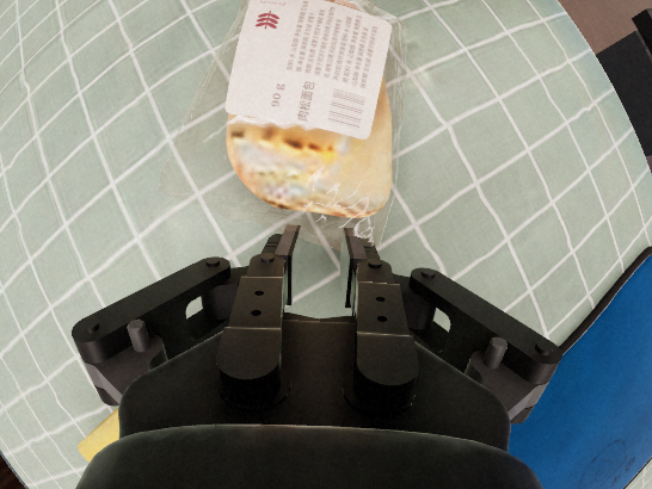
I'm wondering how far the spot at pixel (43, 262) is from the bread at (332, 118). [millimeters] 213
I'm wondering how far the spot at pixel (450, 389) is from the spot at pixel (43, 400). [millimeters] 288
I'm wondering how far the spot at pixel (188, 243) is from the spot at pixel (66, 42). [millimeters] 195
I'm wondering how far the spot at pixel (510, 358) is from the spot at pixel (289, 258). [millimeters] 82
